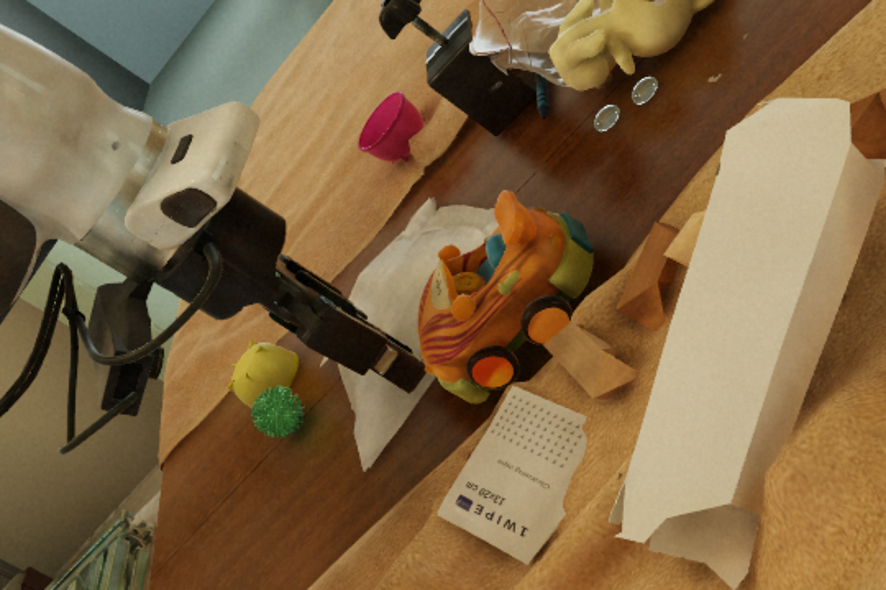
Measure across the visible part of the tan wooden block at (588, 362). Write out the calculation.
Actual size ≈ 2.5 cm
Opposite edges: (574, 377), (607, 344)
Apparent size = sqrt((607 - 574)^2 + (377 - 344)^2) = 47 px
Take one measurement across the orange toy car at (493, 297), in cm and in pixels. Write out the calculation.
Actual size ≈ 12.3 cm
Opposite edges: (425, 371), (570, 216)
Apparent size = sqrt((570 - 425)^2 + (371 - 216)^2) = 212 px
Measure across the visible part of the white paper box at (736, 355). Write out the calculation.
Actual size ≈ 19.5 cm
Opposite edges: (667, 555), (825, 98)
Apparent size = sqrt((825 - 667)^2 + (555 - 98)^2) = 484 px
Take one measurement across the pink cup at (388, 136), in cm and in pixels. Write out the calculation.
Actual size ≈ 5.5 cm
Opposite edges: (379, 158), (406, 98)
Apparent size = sqrt((406 - 379)^2 + (158 - 98)^2) = 66 px
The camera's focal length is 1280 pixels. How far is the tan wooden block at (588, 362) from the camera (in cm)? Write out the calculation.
Distance = focal length * actual size / apparent size = 1280 * 2.5 / 47 = 68.1 cm
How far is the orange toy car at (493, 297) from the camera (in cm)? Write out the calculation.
Distance = focal length * actual size / apparent size = 1280 * 12.3 / 212 = 74.3 cm
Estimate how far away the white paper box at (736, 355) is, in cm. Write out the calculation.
Distance = focal length * actual size / apparent size = 1280 * 19.5 / 484 = 51.6 cm
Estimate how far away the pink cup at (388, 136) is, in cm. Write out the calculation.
Distance = focal length * actual size / apparent size = 1280 * 5.5 / 66 = 106.7 cm
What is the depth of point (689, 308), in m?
0.519
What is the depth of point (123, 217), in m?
0.709
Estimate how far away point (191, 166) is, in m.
0.689
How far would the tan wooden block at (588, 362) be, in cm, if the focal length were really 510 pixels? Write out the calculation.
Distance = focal length * actual size / apparent size = 510 * 2.5 / 47 = 27.1 cm
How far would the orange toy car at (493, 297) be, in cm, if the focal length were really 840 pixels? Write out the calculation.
Distance = focal length * actual size / apparent size = 840 * 12.3 / 212 = 48.7 cm
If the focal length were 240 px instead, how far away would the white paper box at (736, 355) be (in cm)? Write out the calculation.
Distance = focal length * actual size / apparent size = 240 * 19.5 / 484 = 9.7 cm
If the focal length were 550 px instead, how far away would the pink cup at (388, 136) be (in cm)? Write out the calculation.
Distance = focal length * actual size / apparent size = 550 * 5.5 / 66 = 45.8 cm
